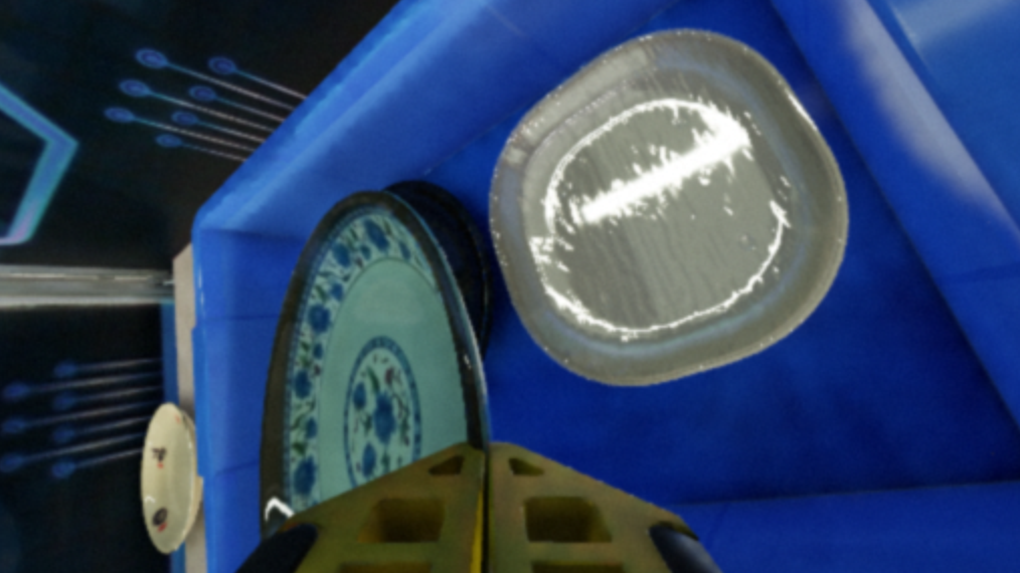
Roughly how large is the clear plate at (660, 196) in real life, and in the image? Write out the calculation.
Actual span ≈ 14.3 cm
Edges: (507, 288), (819, 132)
Apparent span = √((819 - 507)² + (288 - 132)²) = 349 px
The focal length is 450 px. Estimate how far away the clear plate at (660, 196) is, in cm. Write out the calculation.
Depth = focal length × actual span / apparent span = 450 × 14.3 / 349 = 18.4 cm
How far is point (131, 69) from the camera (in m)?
0.324
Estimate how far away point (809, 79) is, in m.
0.177
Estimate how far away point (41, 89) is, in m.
0.319
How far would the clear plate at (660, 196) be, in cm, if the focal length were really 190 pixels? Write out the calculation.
Depth = focal length × actual span / apparent span = 190 × 14.3 / 349 = 7.8 cm
